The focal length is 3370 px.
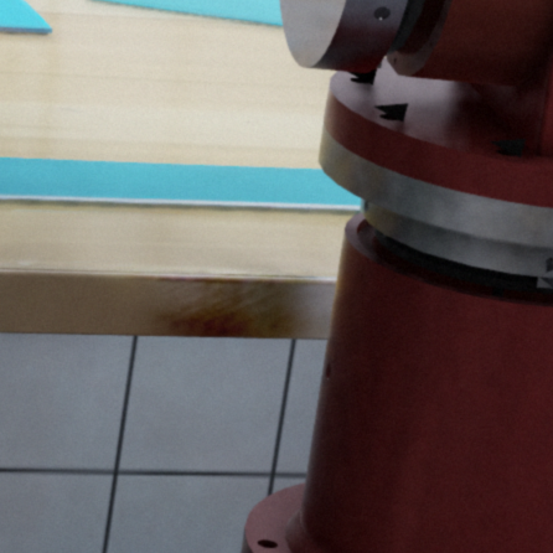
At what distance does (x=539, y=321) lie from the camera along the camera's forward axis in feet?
3.319

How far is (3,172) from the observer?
1346mm

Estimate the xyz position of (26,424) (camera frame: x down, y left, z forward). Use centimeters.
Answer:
(8.6, 14.6, 196.7)

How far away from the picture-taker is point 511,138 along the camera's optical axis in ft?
3.314

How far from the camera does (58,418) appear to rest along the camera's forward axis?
6.471ft

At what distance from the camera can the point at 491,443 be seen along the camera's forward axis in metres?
1.023

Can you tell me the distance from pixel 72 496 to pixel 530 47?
104.0 centimetres

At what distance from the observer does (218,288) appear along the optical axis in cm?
126.9

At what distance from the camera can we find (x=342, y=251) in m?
1.053

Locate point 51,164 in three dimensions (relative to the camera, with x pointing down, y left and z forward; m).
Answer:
(-0.046, 0.091, 1.368)

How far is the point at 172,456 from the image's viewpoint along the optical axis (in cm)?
200.7

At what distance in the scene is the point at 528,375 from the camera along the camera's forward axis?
1017 mm

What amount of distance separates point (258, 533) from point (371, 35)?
0.612 feet

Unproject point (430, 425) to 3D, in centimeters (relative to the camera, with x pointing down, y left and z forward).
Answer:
(4.5, -4.7, 102.5)
